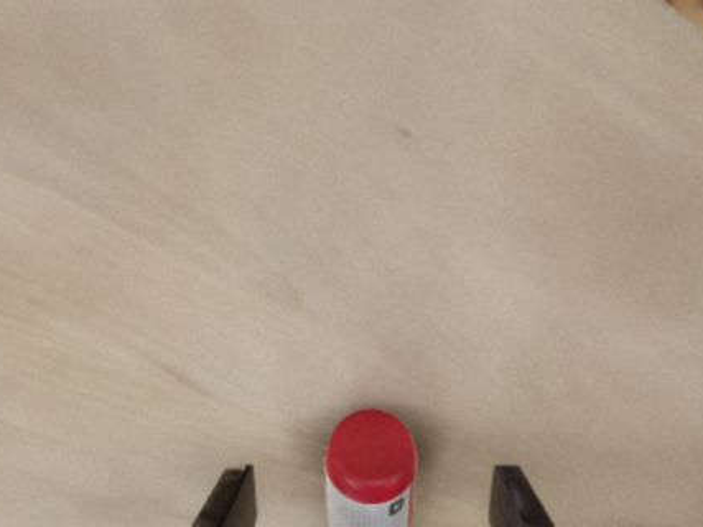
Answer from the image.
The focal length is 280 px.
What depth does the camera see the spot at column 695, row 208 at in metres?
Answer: The distance between the lens and the spot at column 695, row 208 is 0.069 metres.
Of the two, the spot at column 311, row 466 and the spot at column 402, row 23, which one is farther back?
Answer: Comparing the spot at column 402, row 23 and the spot at column 311, row 466, the more distant object is the spot at column 311, row 466.
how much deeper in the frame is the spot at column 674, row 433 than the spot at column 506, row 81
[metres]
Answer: Along the optical axis, the spot at column 674, row 433 is offset behind the spot at column 506, row 81 by 0.026 metres.
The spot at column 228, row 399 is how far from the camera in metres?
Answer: The camera depth at the spot at column 228, row 399 is 0.097 metres.
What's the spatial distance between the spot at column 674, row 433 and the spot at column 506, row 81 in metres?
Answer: The straight-line distance between the spot at column 674, row 433 and the spot at column 506, row 81 is 0.130 metres.
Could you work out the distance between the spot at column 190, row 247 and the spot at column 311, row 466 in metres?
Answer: The spot at column 311, row 466 lies at a distance from the spot at column 190, row 247 of about 0.086 metres.
